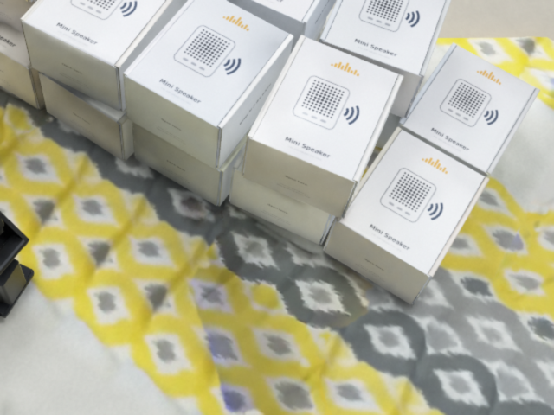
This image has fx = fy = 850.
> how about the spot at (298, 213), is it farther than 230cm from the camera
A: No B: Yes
A
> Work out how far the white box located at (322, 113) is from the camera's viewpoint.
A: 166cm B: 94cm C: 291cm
B
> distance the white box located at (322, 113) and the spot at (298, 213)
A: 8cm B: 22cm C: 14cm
C
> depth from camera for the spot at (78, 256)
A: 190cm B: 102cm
B
